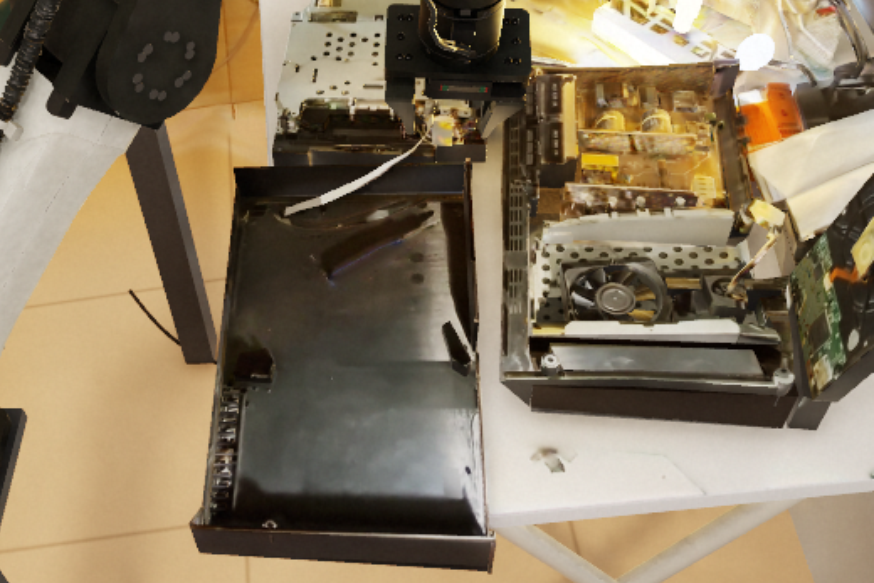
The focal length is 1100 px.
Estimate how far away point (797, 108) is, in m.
0.854
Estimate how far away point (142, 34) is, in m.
0.502
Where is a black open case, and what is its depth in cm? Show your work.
Location: (325, 420)
Opposite edges: (218, 347), (478, 366)
Size in pixels = √((478 − 218)² + (366 − 347)²) = 261 px
Actual size ≈ 18.4 cm
Depth = focal length × actual size / size in pixels = 1100 × 18.4 / 261 = 77.5 cm
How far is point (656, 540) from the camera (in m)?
1.342
